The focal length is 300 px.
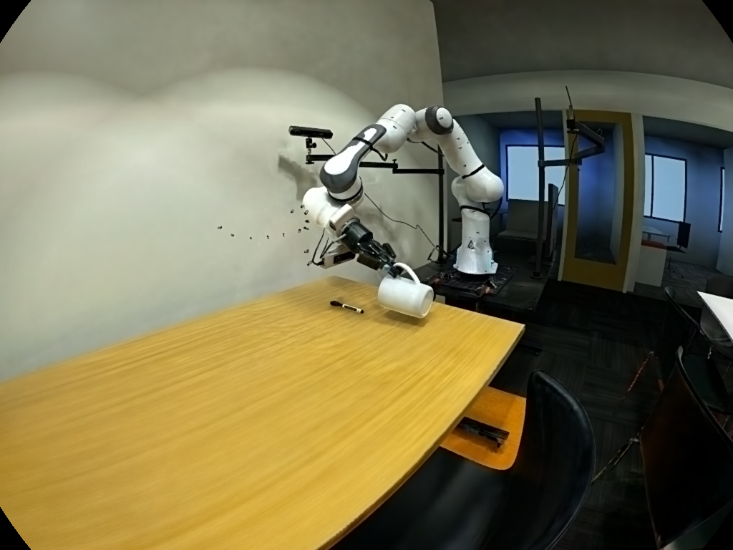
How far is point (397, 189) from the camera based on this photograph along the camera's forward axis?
1.67 metres

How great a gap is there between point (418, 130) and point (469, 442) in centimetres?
135.6

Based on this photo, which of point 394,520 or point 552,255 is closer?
point 394,520

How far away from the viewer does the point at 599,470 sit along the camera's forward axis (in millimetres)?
850

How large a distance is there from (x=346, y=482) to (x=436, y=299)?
199.5 centimetres

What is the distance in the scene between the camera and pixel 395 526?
1.677 ft

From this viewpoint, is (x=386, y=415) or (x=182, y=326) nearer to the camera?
(x=386, y=415)

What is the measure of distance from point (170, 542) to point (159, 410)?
0.27 metres

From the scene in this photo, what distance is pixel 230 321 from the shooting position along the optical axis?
2.588 feet

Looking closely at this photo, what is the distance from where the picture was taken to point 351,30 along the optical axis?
1.19 meters

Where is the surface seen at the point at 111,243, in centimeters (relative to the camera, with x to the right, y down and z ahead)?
(-78.0, -9.7, 67.6)

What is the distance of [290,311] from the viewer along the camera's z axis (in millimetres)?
853

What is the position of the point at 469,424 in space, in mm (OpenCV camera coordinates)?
(480, 697, 1221)

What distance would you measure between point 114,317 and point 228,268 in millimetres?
453

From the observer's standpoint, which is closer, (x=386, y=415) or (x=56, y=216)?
(x=386, y=415)

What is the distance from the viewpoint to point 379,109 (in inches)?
57.11

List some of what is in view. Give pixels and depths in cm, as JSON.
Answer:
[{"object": "white cup", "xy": [412, 304], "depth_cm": 70.2}]

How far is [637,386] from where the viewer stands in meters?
1.29
